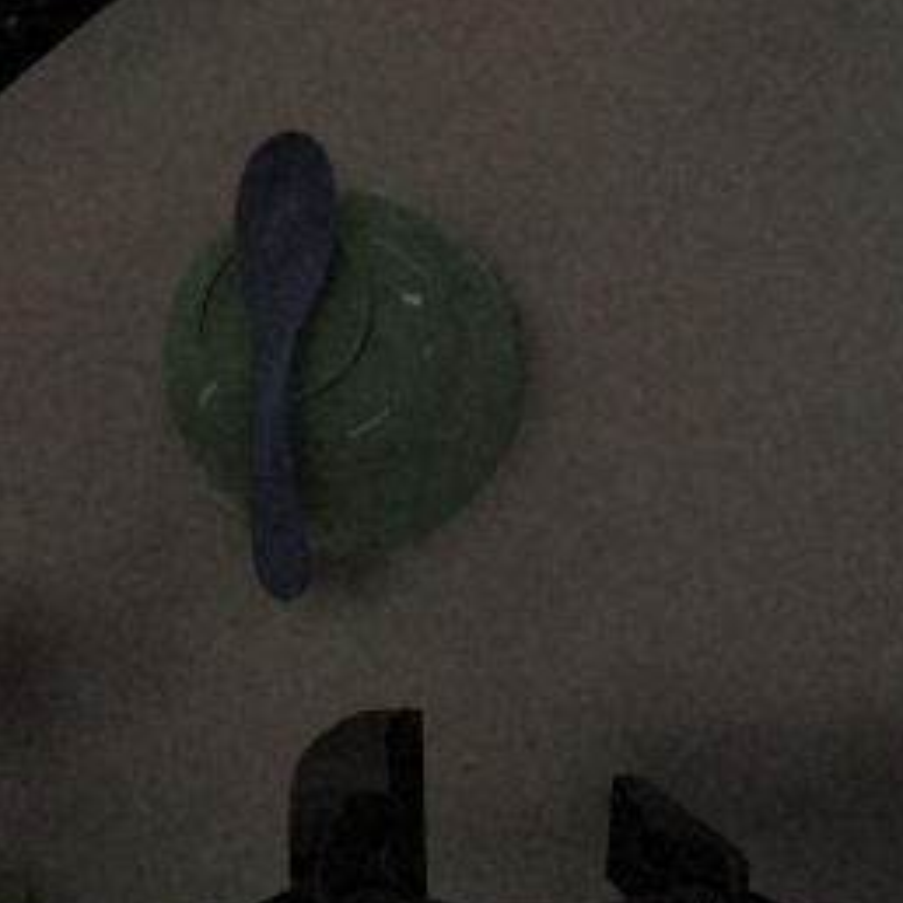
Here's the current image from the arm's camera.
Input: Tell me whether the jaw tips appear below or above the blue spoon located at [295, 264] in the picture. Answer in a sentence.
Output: In the picture, the jaw tips are below the blue spoon located at [295, 264].
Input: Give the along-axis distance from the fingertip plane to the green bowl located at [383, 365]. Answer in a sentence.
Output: The fingertips would come level with the green bowl located at [383, 365] after a forward move of 90 mm.
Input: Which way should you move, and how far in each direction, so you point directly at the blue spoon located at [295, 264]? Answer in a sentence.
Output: For a straight-on approach to the blue spoon located at [295, 264], shift the end effector 72 mm left and 142 mm up.
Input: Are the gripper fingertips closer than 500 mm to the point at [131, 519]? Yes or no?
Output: yes
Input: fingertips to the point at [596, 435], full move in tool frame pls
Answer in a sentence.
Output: Relative to the jaws and in their own frame, the point at [596, 435] is 34 mm right, 84 mm up and 145 mm forward.
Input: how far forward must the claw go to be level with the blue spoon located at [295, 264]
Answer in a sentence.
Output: The along-axis distance from the fingertips to the blue spoon located at [295, 264] works out to 93 mm.
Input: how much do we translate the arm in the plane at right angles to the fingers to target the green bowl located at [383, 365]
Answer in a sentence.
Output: Pointing the fingers straight at the green bowl located at [383, 365] calls for a shift of 41 mm left and 107 mm up.
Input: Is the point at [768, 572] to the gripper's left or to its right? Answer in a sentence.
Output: In the photo, the point at [768, 572] is found to the right of the gripper.
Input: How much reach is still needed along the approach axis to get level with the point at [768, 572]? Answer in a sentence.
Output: The along-axis distance from the fingertips to the point at [768, 572] works out to 124 mm.
